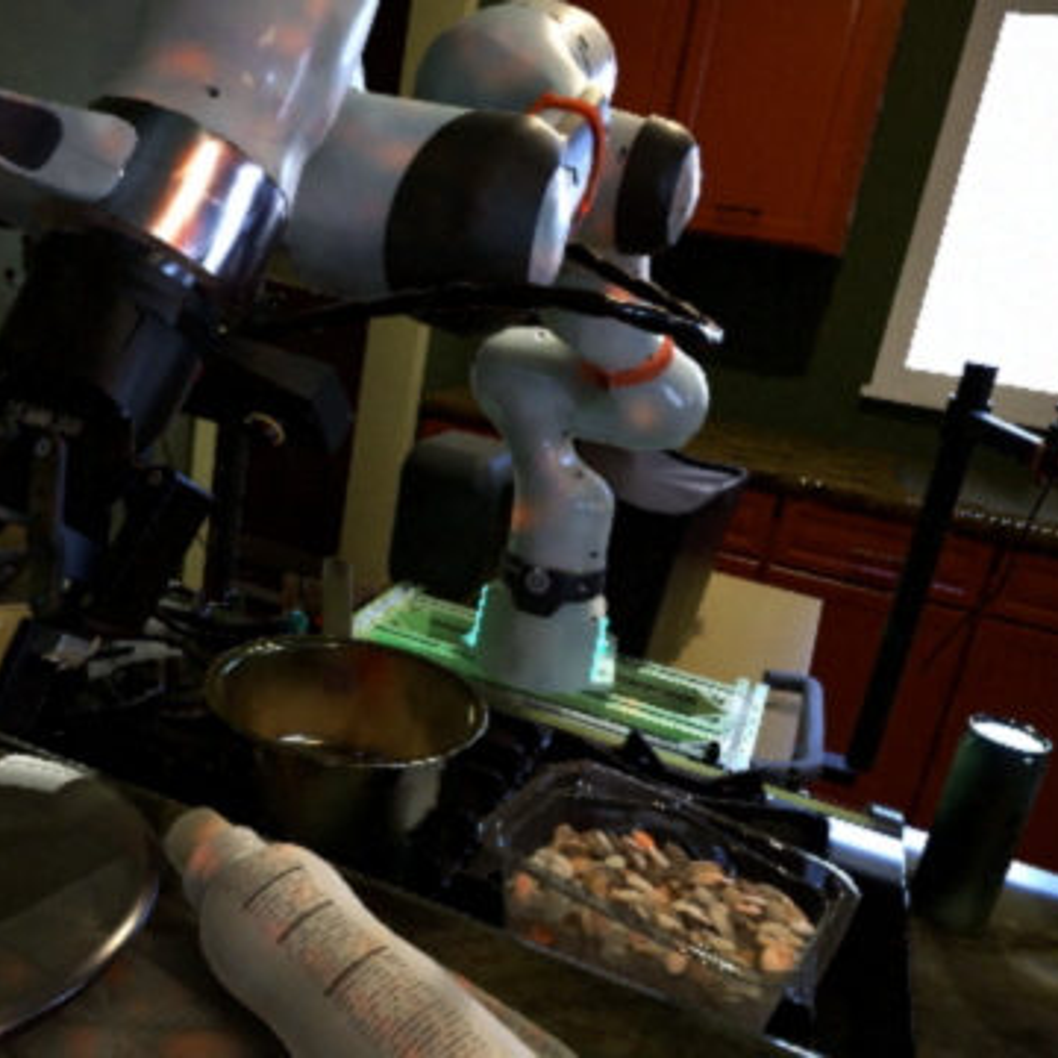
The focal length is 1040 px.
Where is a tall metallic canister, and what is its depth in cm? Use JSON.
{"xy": [991, 833], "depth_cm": 73.4}
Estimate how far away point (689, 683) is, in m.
1.29
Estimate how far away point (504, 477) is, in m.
1.49
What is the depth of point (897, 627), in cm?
115.5
